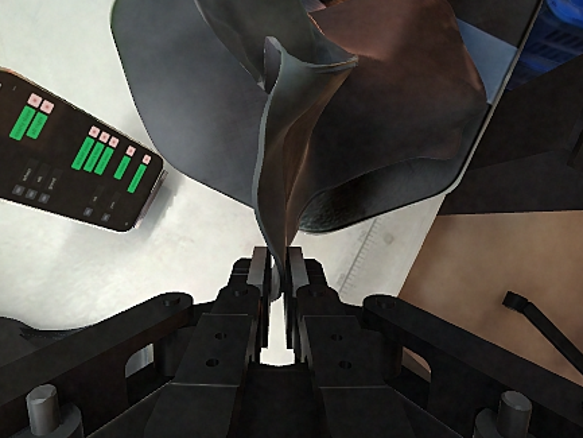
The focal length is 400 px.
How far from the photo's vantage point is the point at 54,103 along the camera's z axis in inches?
10.50

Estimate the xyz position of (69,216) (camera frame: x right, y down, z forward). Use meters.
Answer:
(-0.175, -0.002, 0.308)

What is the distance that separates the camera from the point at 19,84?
0.245m

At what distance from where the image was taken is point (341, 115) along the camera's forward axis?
0.179 meters

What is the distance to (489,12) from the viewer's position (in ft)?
0.821

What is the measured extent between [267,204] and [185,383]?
5.7 centimetres

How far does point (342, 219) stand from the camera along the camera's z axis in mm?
242

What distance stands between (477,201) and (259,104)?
0.647 meters

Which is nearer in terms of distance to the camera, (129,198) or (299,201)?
(299,201)

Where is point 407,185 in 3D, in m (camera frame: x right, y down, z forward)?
(0.070, -0.021, 0.246)

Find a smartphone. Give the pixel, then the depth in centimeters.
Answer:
(50, 175), 28.3 centimeters

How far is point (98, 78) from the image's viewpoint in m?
0.400

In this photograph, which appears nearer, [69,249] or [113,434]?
[113,434]

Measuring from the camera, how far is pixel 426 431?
7.1 centimetres

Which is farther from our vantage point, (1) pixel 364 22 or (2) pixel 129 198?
(2) pixel 129 198

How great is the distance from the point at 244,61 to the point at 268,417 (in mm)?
85

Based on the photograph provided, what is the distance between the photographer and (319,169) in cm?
19.3

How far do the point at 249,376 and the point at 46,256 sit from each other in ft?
1.289
